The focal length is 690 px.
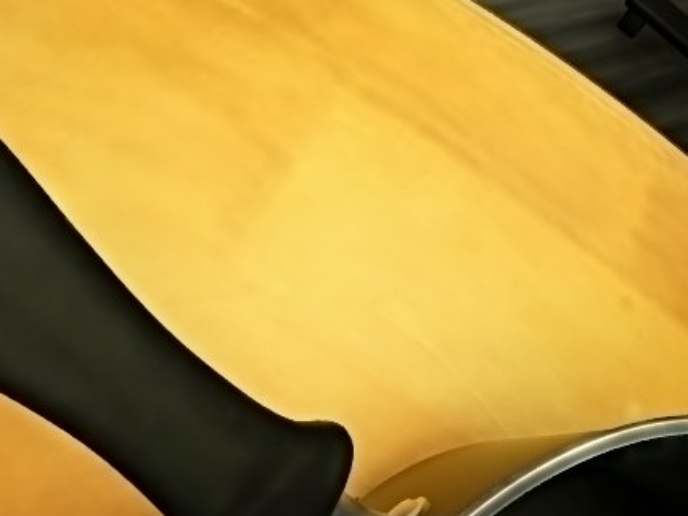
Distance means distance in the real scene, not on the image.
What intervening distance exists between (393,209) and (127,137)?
94 mm

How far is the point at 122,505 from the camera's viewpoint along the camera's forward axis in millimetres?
199

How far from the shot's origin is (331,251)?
9.04 inches

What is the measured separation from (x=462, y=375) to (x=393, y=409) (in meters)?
0.026

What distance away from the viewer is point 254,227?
0.228m

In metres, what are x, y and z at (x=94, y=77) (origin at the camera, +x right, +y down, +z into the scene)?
(-0.088, -0.067, 0.234)

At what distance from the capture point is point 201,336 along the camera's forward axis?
0.216 meters

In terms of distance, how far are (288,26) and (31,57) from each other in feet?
0.316

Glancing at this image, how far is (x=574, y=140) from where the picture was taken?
256 millimetres

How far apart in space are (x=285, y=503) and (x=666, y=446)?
0.105 m

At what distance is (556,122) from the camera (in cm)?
25.6

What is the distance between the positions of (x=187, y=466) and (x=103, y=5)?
0.661ft

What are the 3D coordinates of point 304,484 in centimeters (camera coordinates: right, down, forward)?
(-0.6, 3.7, 11.0)

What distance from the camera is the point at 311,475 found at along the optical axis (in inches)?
4.35

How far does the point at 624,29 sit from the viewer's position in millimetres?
1157

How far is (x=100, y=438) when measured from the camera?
9.8 centimetres

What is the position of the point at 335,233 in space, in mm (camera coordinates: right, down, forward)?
(-3, -8, 231)
